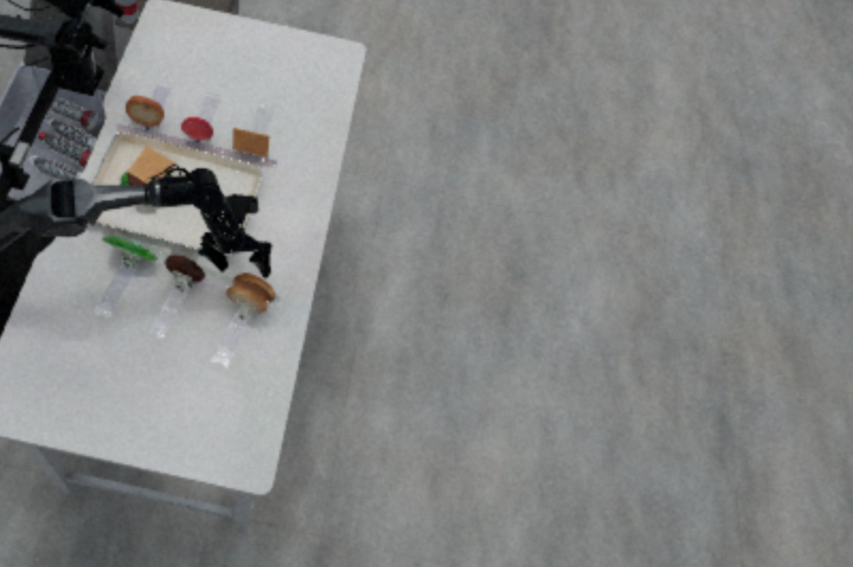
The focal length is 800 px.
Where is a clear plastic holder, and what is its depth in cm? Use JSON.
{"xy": [122, 273], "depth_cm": 172.4}
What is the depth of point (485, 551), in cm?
222.0
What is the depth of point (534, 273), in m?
2.70
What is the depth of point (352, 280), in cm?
261.6
